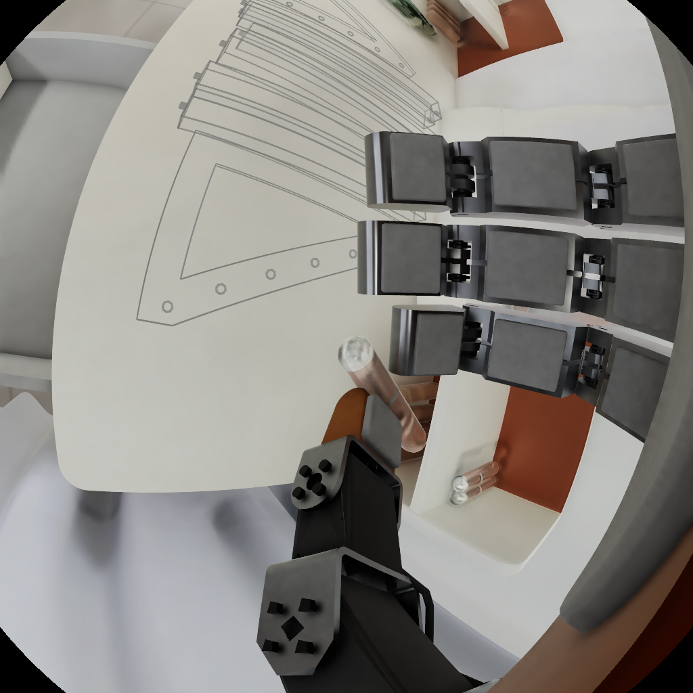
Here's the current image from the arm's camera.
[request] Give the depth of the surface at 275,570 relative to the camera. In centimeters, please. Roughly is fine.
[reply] The surface at 275,570 lies at roughly 6 centimeters from the camera.
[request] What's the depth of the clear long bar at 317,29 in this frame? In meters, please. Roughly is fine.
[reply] In this image, the depth of the clear long bar at 317,29 is roughly 0.19 meters.
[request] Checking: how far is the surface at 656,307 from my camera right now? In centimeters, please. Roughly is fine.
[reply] The range from the camera to the surface at 656,307 is 6 centimeters.
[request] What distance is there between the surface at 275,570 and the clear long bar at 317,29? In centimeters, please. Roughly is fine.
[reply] The distance from the surface at 275,570 to the clear long bar at 317,29 is 40 centimeters.
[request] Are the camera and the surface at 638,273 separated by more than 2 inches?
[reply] Yes
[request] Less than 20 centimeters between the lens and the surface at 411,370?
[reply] Yes
